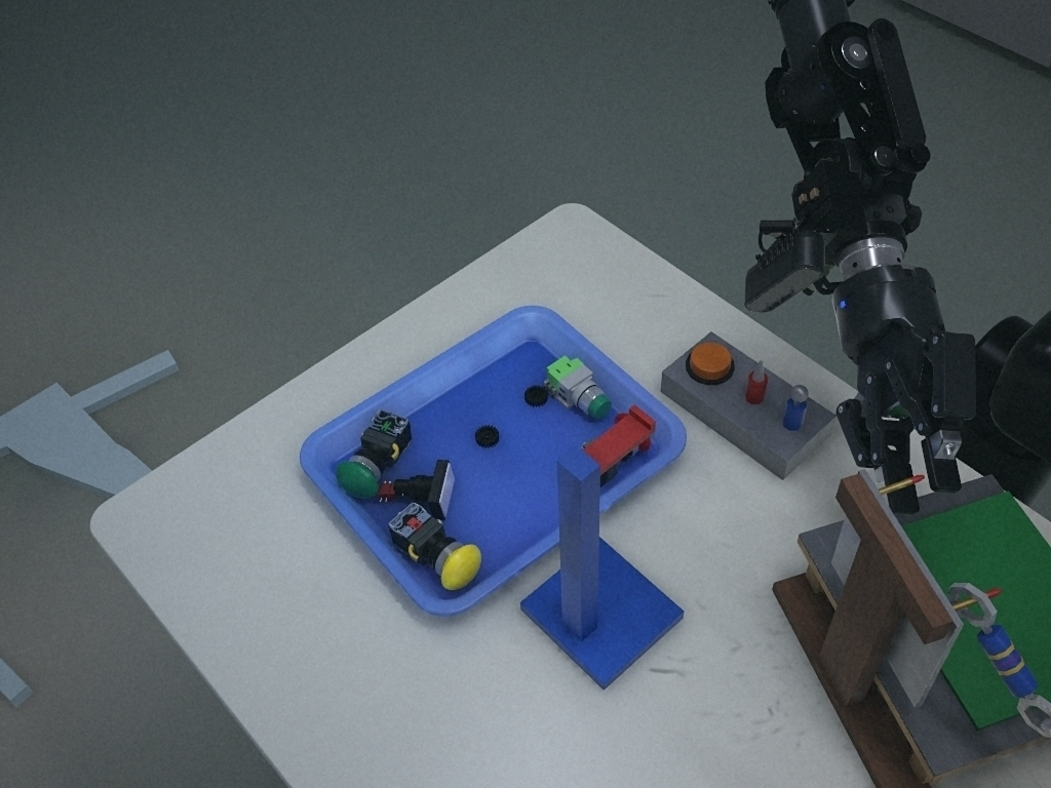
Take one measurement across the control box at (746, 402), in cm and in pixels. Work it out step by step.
True size ≈ 14.8 cm
Edges: (681, 355), (814, 451)
Size in the image = √((814 - 681)² + (451 - 355)²) = 164 px
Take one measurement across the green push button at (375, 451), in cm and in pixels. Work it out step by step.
True size ≈ 8.6 cm
Edges: (347, 492), (401, 415)
Size in the image = √((401 - 347)² + (492 - 415)²) = 94 px
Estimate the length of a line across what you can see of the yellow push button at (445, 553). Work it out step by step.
True size ≈ 8.5 cm
Edges: (398, 515), (473, 577)
Size in the image = √((473 - 398)² + (577 - 515)²) = 97 px
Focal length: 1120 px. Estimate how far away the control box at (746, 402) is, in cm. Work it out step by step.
Distance from the camera = focal length · true size / size in the image = 1120 · 14.8 / 164 = 101.1 cm
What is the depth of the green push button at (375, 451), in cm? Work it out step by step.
Distance from the camera = focal length · true size / size in the image = 1120 · 8.6 / 94 = 102.5 cm
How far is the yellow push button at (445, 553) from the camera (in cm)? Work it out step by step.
Distance from the camera = focal length · true size / size in the image = 1120 · 8.5 / 97 = 98.1 cm
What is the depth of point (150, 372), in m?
2.014
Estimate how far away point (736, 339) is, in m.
1.083
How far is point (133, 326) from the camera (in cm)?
212.5
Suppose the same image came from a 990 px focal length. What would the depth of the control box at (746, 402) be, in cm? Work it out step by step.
Distance from the camera = focal length · true size / size in the image = 990 · 14.8 / 164 = 89.3 cm
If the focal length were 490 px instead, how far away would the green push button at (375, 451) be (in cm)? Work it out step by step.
Distance from the camera = focal length · true size / size in the image = 490 · 8.6 / 94 = 44.8 cm
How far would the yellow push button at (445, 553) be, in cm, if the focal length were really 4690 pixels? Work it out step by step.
Distance from the camera = focal length · true size / size in the image = 4690 · 8.5 / 97 = 411.0 cm
